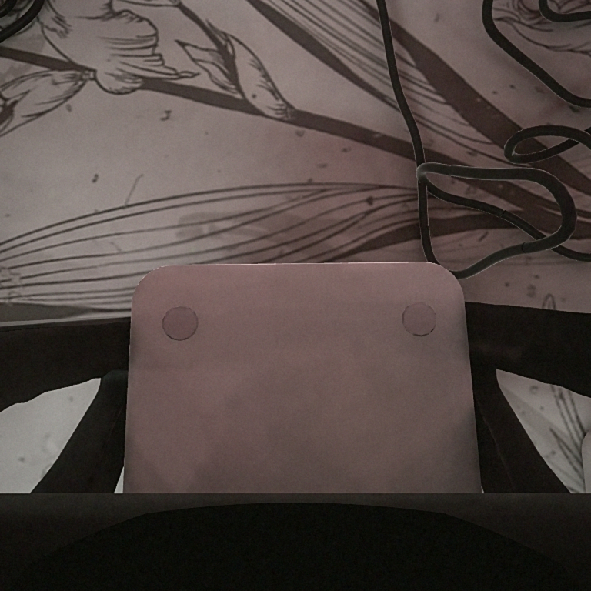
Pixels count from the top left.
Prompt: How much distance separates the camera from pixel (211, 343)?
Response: roughly 8.4 cm

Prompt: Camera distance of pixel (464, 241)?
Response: roughly 13.7 cm

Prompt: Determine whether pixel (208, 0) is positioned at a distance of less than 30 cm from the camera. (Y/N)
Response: Y

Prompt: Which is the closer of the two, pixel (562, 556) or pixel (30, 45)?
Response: pixel (562, 556)

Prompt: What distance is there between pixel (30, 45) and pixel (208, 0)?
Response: roughly 6.2 cm

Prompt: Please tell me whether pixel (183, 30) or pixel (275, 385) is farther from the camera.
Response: pixel (183, 30)

